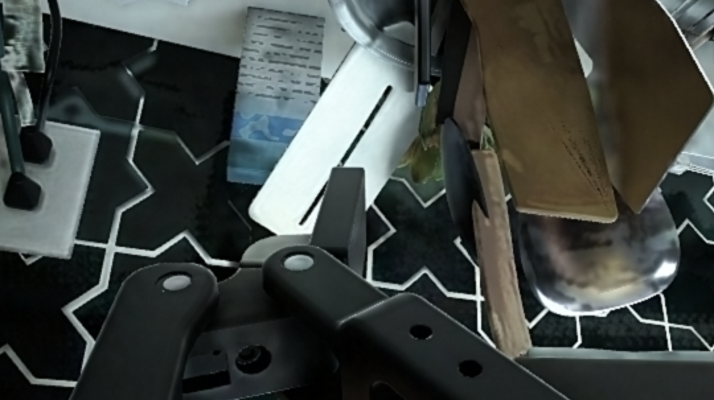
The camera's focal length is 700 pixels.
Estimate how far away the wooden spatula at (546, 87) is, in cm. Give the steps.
Real size ≈ 5.0 cm
Edge pixels: (484, 107), (584, 76)
Size in the image = √((584 - 484)² + (107 - 76)²) = 105 px
Depth = focal length × real size / size in the image = 700 × 5.0 / 105 = 33.3 cm
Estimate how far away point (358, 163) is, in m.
0.423
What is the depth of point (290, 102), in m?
0.573
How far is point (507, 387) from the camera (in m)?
0.081
